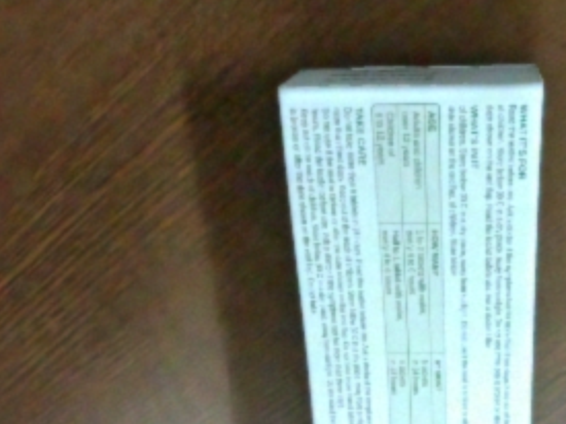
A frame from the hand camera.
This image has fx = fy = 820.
what depth is the white box at (392,163) at
No need to be exact. Use a full sentence.
Answer:
From the viewpoint of this photo, the white box at (392,163) is 16 centimetres away.
How far is the spot at (151,334) from the white box at (392,163)? No need to be exact. Use a full sentence.
Answer:
The straight-line distance between the spot at (151,334) and the white box at (392,163) is 9 centimetres.
Which one is deeper in the image, the spot at (151,334) or the spot at (367,108)? Use a full sentence.
Answer:
Between the spot at (367,108) and the spot at (151,334), the one lying at greater depth is the spot at (151,334).
How far is the spot at (210,266) beyond the spot at (451,210) as seen from the camera? No need to be exact. Use a full sentence.
Answer:
From the viewpoint, the spot at (210,266) is farther than the spot at (451,210) by approximately 4 centimetres.
Looking at this photo, what's the depth of the spot at (213,182)? No need to be exact. Use a full sentence.
Answer:
The camera sees the spot at (213,182) at a depth of 20 centimetres.
Give me the depth of the spot at (422,223). No need to be exact. Use a full sentence.
Answer:
The spot at (422,223) sits 16 centimetres from the camera.
Depth of the spot at (326,186) from the viewer? No need to be exact. Use a full sentence.
Answer:
The spot at (326,186) lies at roughly 17 centimetres from the camera.
